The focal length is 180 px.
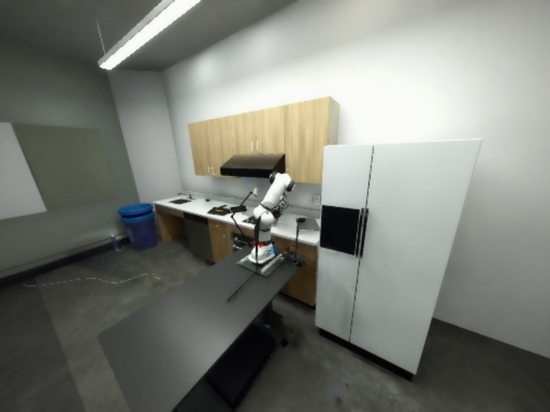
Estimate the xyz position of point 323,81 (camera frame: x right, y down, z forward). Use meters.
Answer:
(0.501, -1.282, 1.811)

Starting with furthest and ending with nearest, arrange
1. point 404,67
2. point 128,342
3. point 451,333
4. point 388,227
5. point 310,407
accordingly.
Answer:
point 451,333 > point 404,67 > point 310,407 > point 388,227 > point 128,342

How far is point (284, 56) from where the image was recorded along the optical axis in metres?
1.957

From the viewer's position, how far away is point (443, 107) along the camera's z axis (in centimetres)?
141.0

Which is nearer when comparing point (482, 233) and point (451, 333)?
point (482, 233)

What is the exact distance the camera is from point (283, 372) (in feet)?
4.606

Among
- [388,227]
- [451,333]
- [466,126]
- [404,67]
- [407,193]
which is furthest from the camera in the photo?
[451,333]

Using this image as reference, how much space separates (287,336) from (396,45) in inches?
104.63

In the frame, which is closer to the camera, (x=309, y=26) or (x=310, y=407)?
(x=310, y=407)

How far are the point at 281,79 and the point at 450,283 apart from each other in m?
2.730

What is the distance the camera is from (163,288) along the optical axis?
2.346m

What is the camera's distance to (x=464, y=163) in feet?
2.900

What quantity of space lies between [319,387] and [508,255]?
5.979 feet

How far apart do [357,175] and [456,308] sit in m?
1.780

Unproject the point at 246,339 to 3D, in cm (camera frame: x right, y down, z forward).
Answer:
(-23.8, 112.0, 148.0)

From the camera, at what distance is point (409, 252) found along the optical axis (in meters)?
1.105

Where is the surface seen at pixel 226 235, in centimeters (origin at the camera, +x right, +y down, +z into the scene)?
(-65.0, 39.3, 235.0)

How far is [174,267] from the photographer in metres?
2.769

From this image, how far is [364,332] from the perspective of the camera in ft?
4.605

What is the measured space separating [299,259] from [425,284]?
0.828m

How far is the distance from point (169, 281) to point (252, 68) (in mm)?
3029

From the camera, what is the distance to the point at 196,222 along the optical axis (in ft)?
8.762

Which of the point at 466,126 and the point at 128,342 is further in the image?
the point at 466,126
